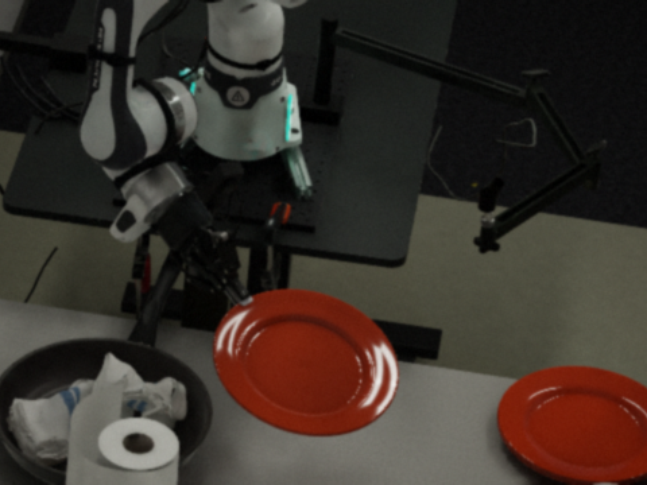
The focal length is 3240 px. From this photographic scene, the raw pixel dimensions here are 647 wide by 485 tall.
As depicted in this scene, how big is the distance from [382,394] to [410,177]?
591 millimetres

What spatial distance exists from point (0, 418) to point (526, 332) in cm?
200.9

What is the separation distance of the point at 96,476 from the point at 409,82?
122.0cm

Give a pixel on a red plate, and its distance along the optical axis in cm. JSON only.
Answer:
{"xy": [330, 377], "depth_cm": 445.6}

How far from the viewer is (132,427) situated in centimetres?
419.9

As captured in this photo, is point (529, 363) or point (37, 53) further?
point (529, 363)

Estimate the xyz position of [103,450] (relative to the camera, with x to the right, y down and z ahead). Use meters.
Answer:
(-0.283, 0.267, 4.158)

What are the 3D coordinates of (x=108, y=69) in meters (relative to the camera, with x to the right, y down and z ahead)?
(-0.290, -0.234, 4.378)

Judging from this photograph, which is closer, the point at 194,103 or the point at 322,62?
the point at 194,103

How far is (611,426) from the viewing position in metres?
4.707

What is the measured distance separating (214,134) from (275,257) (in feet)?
0.682

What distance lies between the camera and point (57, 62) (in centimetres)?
509.5

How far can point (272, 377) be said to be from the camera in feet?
14.545

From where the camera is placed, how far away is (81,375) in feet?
15.420

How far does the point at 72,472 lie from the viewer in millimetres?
4193

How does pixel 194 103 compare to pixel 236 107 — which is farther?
pixel 236 107

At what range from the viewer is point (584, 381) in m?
4.767

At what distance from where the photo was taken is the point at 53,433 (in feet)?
14.846
